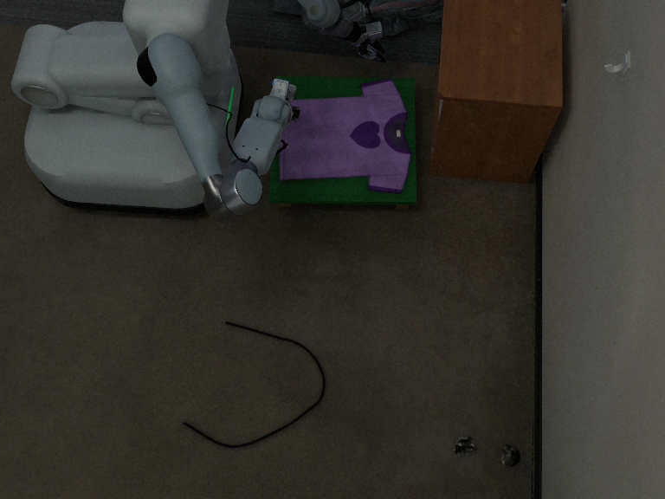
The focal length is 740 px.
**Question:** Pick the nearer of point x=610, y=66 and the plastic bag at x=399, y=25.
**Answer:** point x=610, y=66

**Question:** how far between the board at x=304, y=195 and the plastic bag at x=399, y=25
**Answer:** 2.5 ft

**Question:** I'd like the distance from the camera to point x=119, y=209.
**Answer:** 7.6 ft

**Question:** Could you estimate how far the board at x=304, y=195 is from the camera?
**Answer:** 7.6 ft

